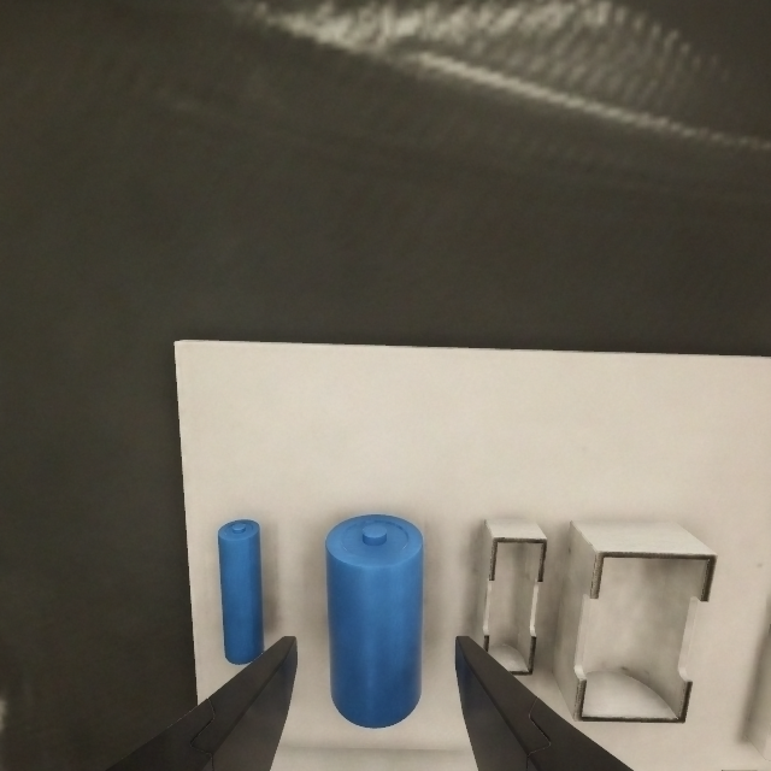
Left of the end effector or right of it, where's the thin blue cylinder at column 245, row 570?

left

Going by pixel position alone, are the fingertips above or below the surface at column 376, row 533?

below

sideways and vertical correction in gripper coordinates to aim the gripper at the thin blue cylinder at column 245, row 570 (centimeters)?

left by 4.5cm, then up by 1.3cm

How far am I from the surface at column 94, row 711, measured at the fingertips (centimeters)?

14.2cm

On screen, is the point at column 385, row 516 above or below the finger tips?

above

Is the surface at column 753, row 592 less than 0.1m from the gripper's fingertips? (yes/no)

no

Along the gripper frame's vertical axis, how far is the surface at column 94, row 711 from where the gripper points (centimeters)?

down by 6.7cm

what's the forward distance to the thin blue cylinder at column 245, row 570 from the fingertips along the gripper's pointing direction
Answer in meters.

0.019m

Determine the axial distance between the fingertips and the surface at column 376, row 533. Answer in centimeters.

1.4cm

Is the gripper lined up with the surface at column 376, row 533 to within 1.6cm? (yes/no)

no

